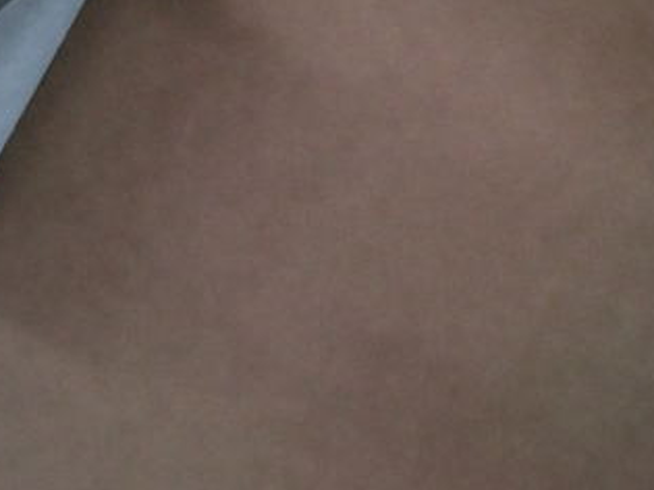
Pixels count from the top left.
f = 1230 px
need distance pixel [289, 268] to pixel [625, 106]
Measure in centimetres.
Best guess: 7.9 centimetres.
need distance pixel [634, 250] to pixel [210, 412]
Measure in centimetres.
Best guess: 10.6 centimetres.
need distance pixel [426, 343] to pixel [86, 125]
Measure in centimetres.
Best guess: 8.6 centimetres.
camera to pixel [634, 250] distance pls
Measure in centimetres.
Maybe 24.7 centimetres.
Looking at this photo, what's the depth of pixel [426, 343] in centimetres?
26.8 centimetres, roughly.
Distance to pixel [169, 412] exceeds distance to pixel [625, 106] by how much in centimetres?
Pixel [169, 412] sits 6.0 centimetres further back.
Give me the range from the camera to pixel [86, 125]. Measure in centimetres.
It's about 25.3 centimetres away.
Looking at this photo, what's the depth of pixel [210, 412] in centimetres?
I'd estimate 28.9 centimetres.
